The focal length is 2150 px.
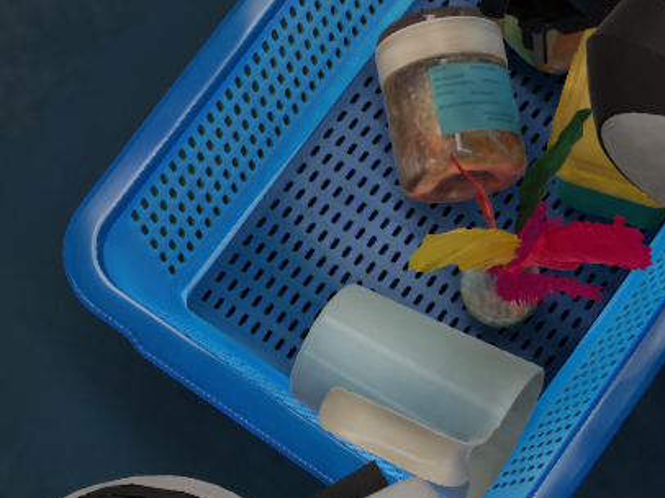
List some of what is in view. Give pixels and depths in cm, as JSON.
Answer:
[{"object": "white cup", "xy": [467, 407], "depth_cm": 101.5}, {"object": "clear jar", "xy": [477, 108], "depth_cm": 107.1}, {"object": "blue basket", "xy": [182, 336], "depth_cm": 100.8}, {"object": "colorful feather toy", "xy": [495, 290], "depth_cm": 107.2}]

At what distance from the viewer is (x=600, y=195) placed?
107.5 cm

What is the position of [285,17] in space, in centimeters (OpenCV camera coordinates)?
(-2.3, -11.6, 107.1)

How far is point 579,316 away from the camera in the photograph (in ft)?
3.623

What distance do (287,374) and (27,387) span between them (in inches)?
5.31

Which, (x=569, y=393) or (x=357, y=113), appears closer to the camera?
(x=569, y=393)

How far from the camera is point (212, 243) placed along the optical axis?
3.692 ft

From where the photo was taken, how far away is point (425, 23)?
1.084 metres

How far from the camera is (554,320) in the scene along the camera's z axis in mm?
1104

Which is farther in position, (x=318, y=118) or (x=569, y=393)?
(x=318, y=118)

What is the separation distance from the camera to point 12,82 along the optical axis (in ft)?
3.830

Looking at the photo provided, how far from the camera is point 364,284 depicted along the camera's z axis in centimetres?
111.5

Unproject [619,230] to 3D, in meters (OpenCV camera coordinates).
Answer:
(0.126, -0.008, 0.936)

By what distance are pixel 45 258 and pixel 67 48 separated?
11.9cm

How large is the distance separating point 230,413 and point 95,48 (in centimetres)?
26.6

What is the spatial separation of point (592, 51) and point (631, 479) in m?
0.399

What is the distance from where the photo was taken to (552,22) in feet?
3.175
